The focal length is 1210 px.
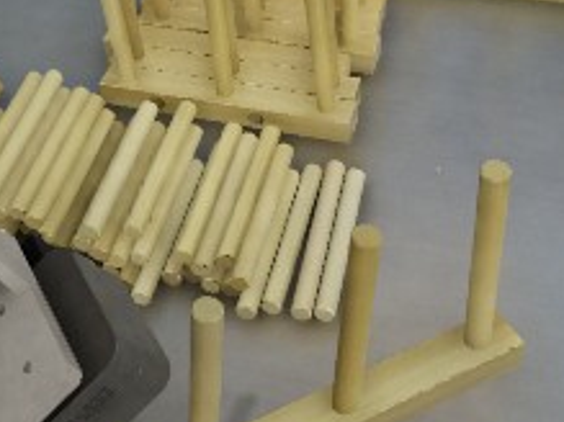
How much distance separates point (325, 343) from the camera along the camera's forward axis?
52.0 cm

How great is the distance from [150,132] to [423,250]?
0.144 m

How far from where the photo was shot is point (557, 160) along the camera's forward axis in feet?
1.934

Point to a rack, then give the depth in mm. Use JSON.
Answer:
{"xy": [261, 32], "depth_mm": 645}

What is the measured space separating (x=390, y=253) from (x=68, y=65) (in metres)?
0.218

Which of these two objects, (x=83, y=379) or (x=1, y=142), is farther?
(x=1, y=142)

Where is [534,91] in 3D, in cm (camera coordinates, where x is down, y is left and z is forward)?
(-6.1, -12.8, 62.4)

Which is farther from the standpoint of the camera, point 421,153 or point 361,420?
point 421,153

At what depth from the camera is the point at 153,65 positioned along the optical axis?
629 mm

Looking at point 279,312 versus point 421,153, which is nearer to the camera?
point 279,312

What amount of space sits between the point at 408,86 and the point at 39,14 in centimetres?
21.9

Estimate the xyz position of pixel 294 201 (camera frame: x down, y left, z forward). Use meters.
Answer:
(-0.004, -0.006, 0.566)

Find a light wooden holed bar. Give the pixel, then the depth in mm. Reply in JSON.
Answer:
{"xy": [439, 361], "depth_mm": 422}

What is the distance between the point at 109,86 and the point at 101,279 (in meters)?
0.322

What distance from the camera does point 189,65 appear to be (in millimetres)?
628

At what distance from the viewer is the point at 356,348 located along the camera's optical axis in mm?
383

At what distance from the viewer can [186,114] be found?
23.08 inches

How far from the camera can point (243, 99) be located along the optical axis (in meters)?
0.608

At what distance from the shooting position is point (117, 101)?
62.7cm
